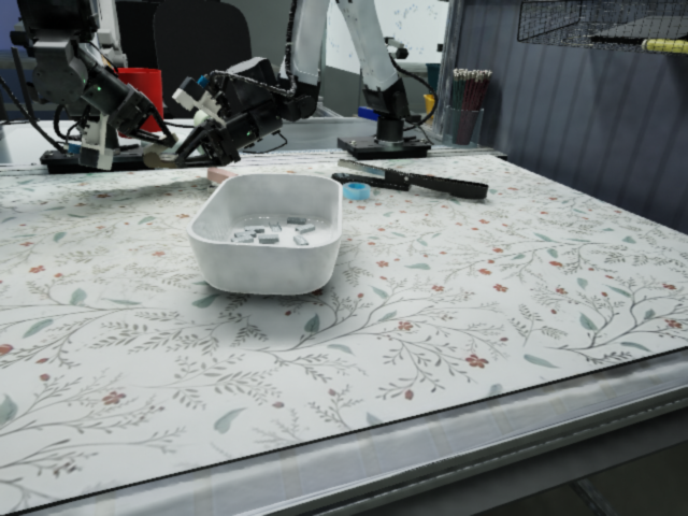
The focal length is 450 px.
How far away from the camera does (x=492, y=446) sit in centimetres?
33.5

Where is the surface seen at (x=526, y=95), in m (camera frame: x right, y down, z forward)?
(0.428, -0.382, 1.051)

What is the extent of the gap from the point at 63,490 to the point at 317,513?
15.9 centimetres

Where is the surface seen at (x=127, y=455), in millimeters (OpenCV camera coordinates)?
(-144, 131, 297)

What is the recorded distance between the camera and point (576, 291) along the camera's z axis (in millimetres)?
523

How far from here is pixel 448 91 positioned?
4.247 feet

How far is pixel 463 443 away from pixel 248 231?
15.36 inches

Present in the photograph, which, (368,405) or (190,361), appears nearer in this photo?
(368,405)

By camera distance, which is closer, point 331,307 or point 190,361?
point 190,361

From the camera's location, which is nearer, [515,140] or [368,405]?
[368,405]

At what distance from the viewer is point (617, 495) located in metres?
1.14

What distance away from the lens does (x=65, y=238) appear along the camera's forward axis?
0.58 meters

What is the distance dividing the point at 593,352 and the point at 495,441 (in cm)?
15.6

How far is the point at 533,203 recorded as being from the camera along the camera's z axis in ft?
2.62

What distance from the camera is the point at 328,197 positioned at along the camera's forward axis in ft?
2.14

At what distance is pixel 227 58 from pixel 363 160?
160.1cm

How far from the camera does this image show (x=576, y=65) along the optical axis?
0.91 meters
